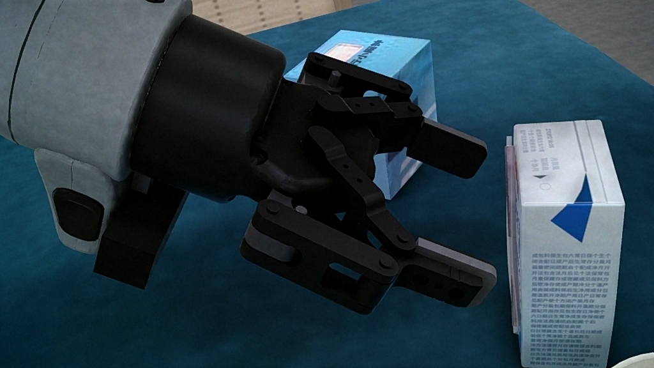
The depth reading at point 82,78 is 27.5 centimetres.
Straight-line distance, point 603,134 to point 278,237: 15.9 centimetres.
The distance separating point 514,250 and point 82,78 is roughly 20.8 centimetres.
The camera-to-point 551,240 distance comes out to 30.1 centimetres.
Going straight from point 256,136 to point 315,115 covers 3.8 centimetres.
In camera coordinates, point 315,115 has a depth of 32.7 centimetres.
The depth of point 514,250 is 34.0 centimetres.
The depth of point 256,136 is 30.0 centimetres.
